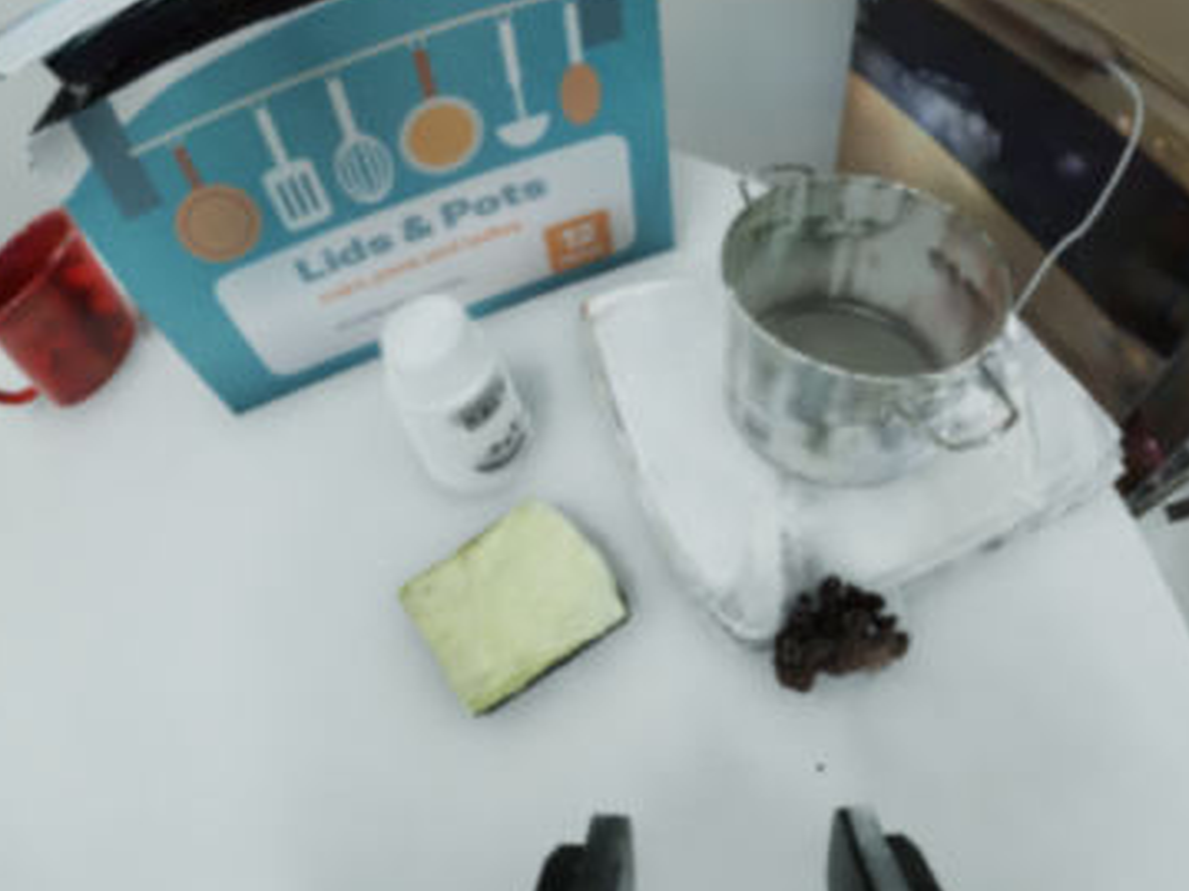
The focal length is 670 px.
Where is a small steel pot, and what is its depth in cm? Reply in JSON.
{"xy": [842, 316], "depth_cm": 27.8}
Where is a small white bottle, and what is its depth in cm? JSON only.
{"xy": [425, 349], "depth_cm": 19.2}
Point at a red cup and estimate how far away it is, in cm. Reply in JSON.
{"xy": [84, 332], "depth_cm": 25.1}
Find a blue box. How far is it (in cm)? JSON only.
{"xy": [379, 104], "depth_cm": 19.9}
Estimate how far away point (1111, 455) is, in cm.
23.2
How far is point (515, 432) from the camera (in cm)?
23.6
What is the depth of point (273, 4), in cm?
16.6
